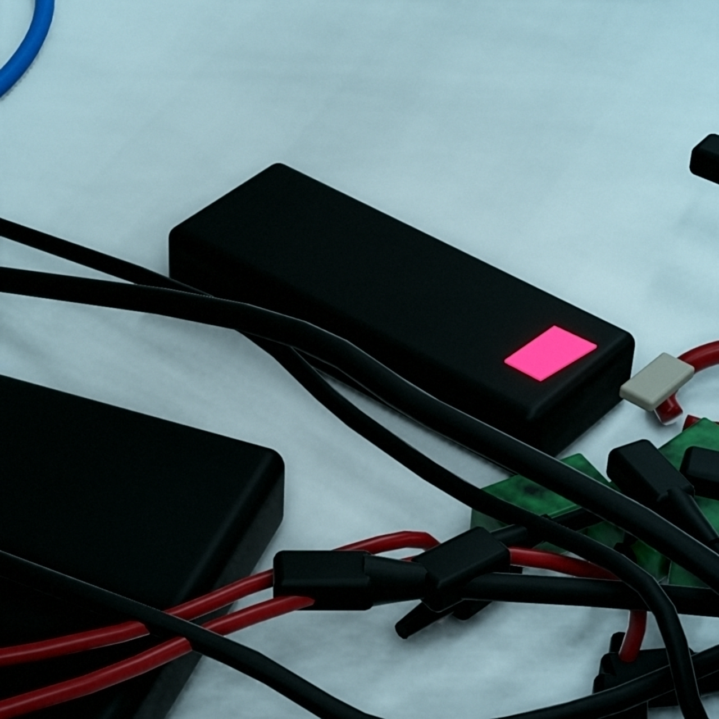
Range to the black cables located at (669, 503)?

~451mm

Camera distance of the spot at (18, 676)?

~410mm

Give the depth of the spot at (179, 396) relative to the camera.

~502mm

